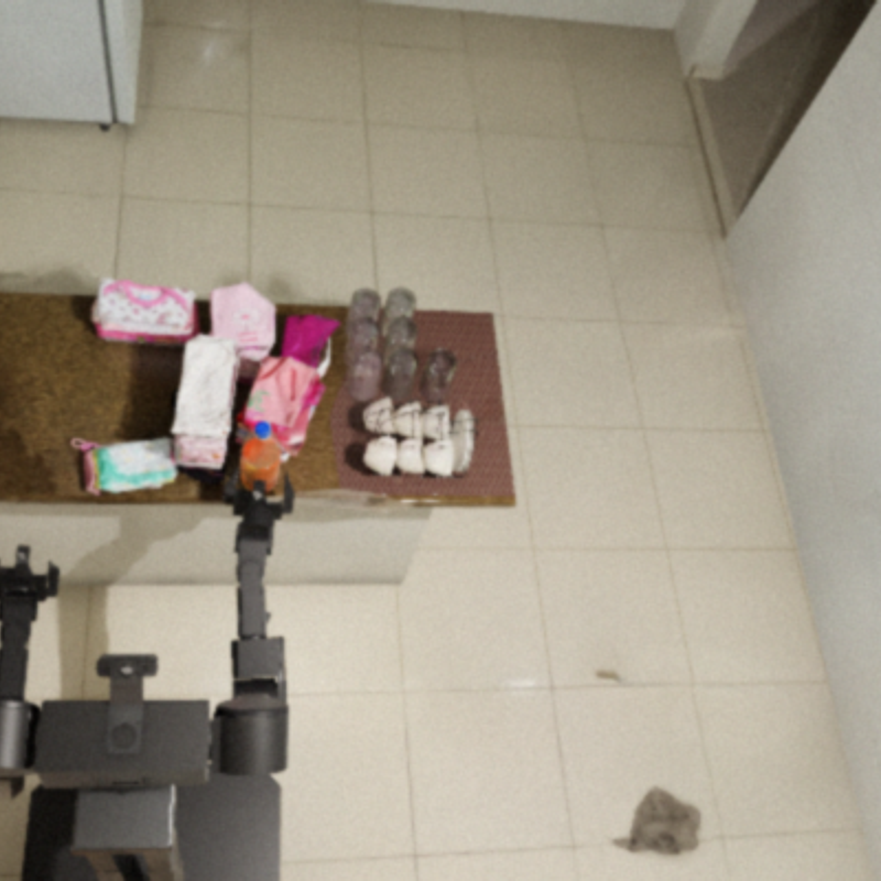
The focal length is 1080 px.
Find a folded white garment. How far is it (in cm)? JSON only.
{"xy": [212, 401], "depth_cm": 223.9}
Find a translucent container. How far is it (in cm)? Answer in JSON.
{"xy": [362, 386], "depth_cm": 246.9}
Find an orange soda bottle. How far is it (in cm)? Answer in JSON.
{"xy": [265, 461], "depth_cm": 222.4}
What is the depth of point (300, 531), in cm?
291.6
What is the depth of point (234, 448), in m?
2.406
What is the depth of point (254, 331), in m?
2.389
